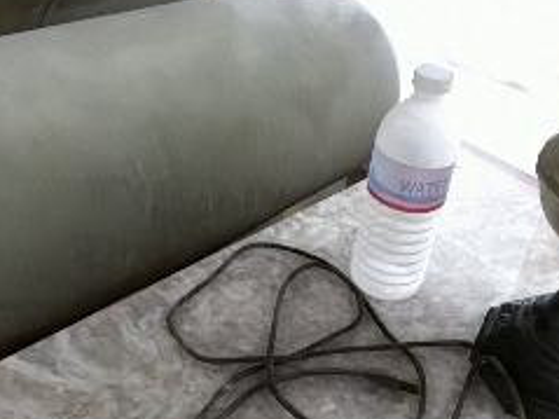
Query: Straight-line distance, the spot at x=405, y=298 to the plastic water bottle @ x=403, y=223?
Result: 8.4 centimeters
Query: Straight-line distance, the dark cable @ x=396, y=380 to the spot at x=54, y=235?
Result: 26.2 centimeters
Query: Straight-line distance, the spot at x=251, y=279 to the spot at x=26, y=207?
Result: 19.6 centimeters
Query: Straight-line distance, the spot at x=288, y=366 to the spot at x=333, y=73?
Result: 29.3 centimeters
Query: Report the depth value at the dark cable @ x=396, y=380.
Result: 52.9 centimeters
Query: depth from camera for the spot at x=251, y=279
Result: 62.1 centimeters
